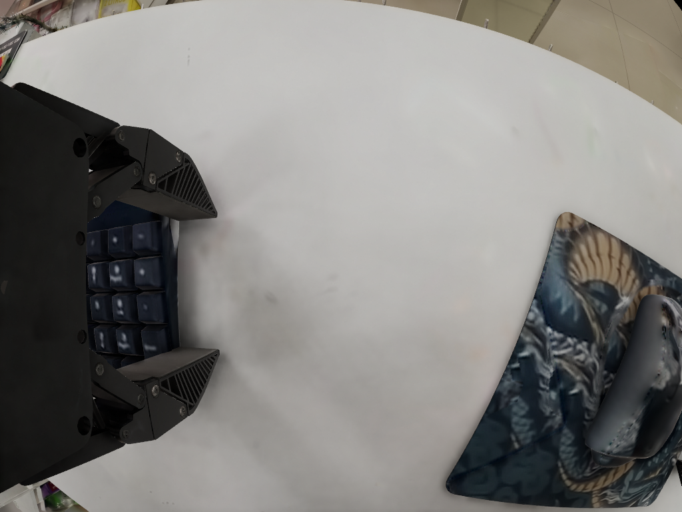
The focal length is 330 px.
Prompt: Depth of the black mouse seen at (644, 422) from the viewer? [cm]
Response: 12.2

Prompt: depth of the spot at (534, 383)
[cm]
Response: 16.1

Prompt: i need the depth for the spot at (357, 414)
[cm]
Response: 17.1

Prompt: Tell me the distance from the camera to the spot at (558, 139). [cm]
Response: 17.3

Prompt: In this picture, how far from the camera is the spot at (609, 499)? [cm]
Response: 14.6

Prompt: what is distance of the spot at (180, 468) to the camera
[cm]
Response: 17.6

